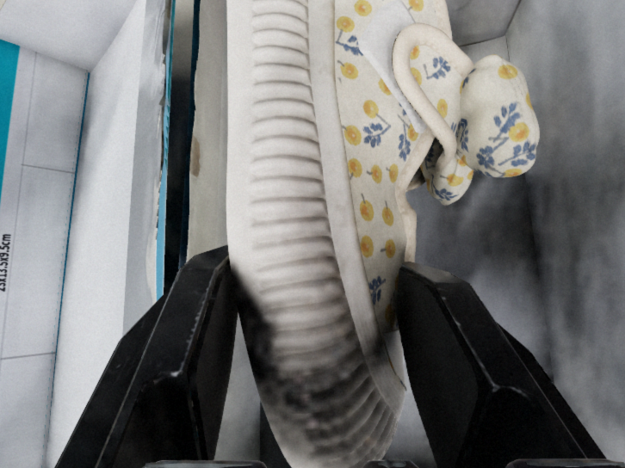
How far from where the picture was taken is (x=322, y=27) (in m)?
0.096

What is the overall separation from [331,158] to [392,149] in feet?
0.068

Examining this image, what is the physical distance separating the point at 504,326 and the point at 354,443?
0.126 m

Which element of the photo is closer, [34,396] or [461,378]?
[461,378]

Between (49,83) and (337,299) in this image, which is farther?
(49,83)

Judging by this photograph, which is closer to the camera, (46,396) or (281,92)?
(281,92)

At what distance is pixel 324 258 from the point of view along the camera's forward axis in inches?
3.26

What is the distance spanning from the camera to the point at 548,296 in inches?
6.89

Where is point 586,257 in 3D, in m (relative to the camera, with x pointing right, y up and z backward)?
(0.099, -0.009, -0.143)

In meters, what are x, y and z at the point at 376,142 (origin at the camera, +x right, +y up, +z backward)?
(0.016, 0.022, -0.096)

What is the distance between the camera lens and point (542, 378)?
66 mm

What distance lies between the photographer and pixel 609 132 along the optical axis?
126 mm

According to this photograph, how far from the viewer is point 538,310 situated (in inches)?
7.13

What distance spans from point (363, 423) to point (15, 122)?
23.4 cm

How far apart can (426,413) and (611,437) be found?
10.0 centimetres

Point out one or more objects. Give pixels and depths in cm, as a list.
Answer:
- shoe (383, 125): 9.7 cm

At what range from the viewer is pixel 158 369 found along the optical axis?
0.182 feet

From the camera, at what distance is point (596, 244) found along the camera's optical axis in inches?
5.37
